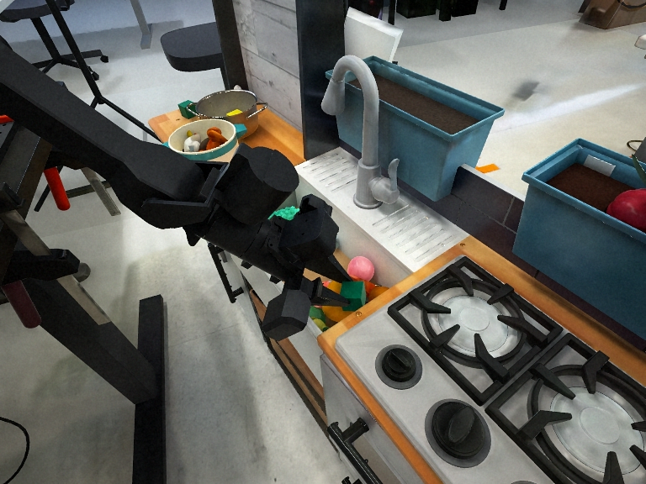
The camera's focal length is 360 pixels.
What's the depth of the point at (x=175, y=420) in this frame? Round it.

~93 cm

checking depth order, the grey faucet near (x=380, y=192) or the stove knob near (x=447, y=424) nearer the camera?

the stove knob

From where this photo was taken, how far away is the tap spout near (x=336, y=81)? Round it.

~52 cm

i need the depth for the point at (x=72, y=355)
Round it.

~108 cm

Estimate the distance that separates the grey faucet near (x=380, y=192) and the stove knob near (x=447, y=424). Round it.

~32 cm

